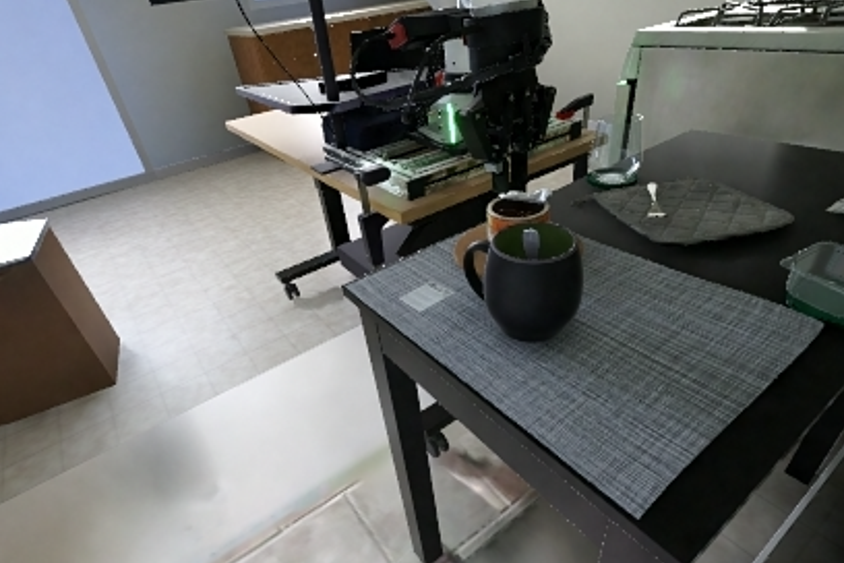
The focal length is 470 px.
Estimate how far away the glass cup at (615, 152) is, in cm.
85.3
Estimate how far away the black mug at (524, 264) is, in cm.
50.6
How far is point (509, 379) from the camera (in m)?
0.475
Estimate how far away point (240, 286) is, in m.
2.184
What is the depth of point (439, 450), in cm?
126.4
